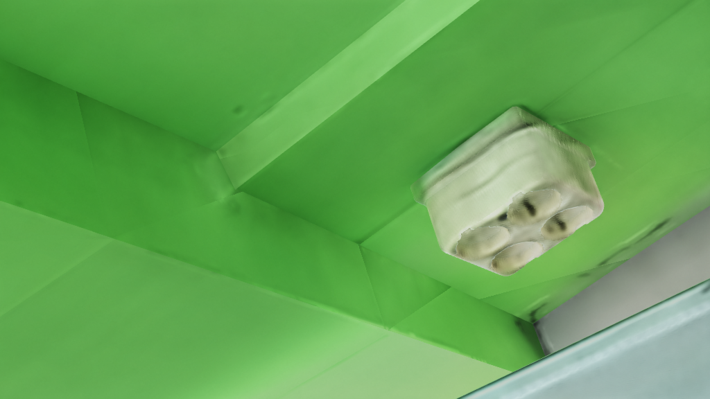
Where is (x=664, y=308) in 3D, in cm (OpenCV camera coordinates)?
(15.2, 5.4, 71.9)

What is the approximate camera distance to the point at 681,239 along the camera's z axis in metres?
1.06

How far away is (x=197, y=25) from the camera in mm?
763

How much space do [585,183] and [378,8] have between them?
18.6 centimetres

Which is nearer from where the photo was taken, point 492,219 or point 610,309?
point 492,219

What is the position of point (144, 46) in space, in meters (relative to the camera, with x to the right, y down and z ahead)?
(-0.110, -0.080, 0.762)

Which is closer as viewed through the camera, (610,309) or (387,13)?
(387,13)

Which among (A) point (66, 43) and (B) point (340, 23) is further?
(B) point (340, 23)

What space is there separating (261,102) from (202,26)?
83 millimetres

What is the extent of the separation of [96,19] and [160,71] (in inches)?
2.35

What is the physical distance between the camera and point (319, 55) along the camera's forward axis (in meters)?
0.82

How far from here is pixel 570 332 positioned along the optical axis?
43.03 inches

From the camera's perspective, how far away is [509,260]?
94.1cm

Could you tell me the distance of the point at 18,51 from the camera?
0.73m

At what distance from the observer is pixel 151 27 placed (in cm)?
75.1

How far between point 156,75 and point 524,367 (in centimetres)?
24.9

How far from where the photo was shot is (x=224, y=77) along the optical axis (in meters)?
0.81

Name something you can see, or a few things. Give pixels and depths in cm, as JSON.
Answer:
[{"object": "cream wall socket", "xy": [494, 216], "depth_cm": 87.1}]
